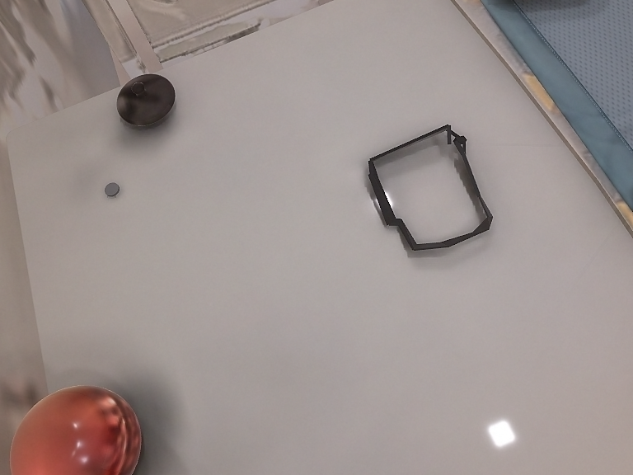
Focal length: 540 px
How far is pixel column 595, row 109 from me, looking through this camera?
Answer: ~60.2 cm.
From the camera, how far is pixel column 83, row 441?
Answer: ~46.2 cm.
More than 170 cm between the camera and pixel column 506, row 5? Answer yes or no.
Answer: No.
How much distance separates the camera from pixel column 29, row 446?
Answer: ~46.1 cm.
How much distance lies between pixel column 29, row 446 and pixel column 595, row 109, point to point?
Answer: ~66.1 cm.
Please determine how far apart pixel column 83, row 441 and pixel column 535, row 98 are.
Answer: ~58.8 cm.
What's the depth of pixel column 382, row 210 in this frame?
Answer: ~58.9 cm.
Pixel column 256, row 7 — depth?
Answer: ~82.0 cm.
